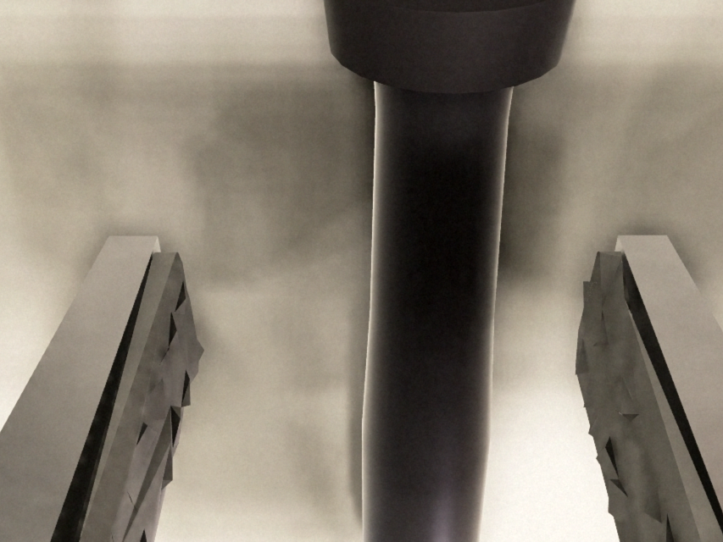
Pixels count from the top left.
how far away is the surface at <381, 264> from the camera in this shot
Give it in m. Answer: 0.075
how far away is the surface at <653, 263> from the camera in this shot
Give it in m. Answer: 0.073
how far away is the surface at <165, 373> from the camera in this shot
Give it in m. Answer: 0.071
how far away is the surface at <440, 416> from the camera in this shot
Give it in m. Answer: 0.082
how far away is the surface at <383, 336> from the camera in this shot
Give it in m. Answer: 0.079
